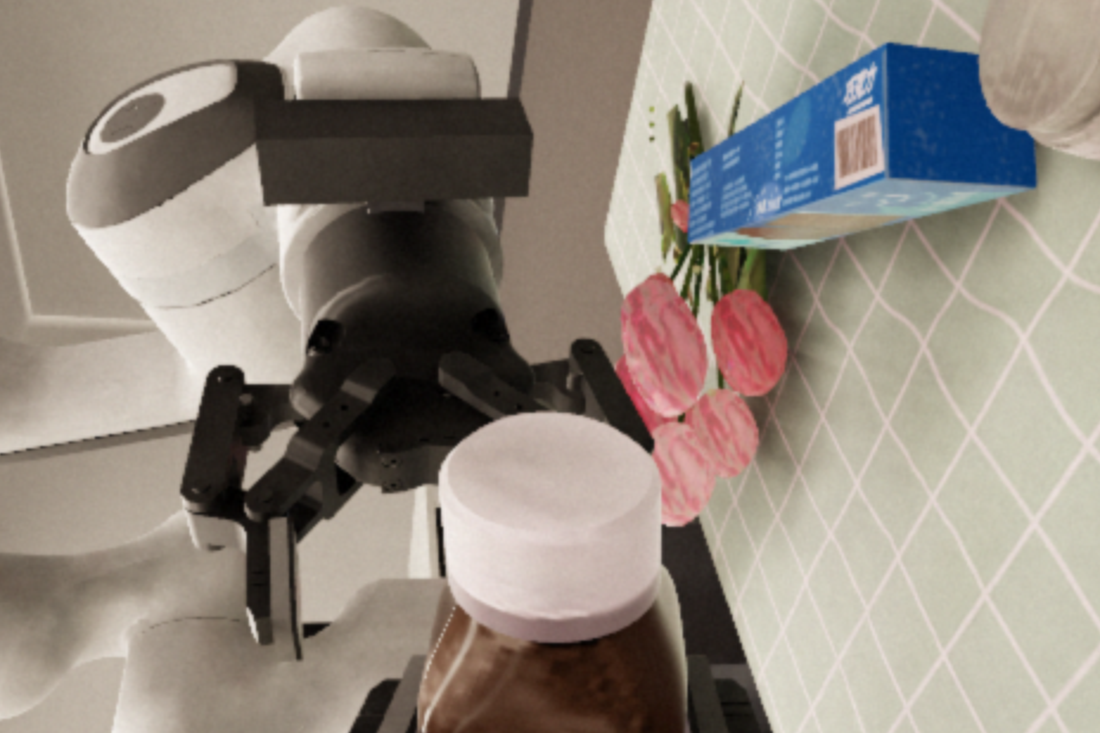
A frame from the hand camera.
Looking at this photo, what's the depth of the dark brown bottle at <534, 575> (mm)?
about 151 mm
Not the length, the width: how wide is the dark brown bottle at <534, 575> (mm)?
about 35 mm
Give me the range from the camera to the blue cookie box. (Unit: mm)
about 369 mm
Calculate the distance from the dark brown bottle at <534, 575> to the small round jar at <1053, 22>. (Unit: mm)
about 249 mm
